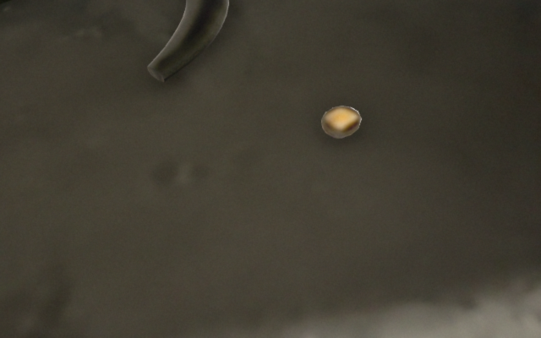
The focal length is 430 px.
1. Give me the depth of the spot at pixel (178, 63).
~16.7 centimeters.
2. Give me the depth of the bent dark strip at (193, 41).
~17.0 centimeters.
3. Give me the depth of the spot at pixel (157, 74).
~16.6 centimeters.
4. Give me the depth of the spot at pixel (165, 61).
~16.6 centimeters.
